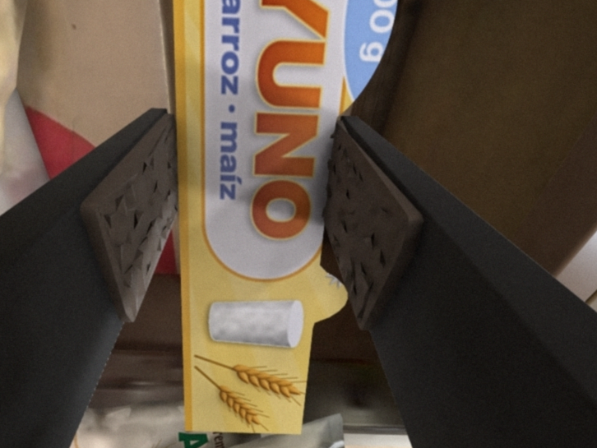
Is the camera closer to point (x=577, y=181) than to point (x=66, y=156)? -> Yes
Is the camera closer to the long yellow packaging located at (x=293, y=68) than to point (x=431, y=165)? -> Yes
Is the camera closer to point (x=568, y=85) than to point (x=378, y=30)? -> No
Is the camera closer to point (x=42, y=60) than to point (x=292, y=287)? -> No
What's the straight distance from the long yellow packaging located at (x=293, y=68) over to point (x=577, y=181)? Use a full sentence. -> The direct distance between the long yellow packaging located at (x=293, y=68) and point (x=577, y=181) works out to 5 inches.
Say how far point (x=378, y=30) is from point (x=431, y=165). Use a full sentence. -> The estimated distance from point (x=431, y=165) to point (x=378, y=30) is 8 inches.
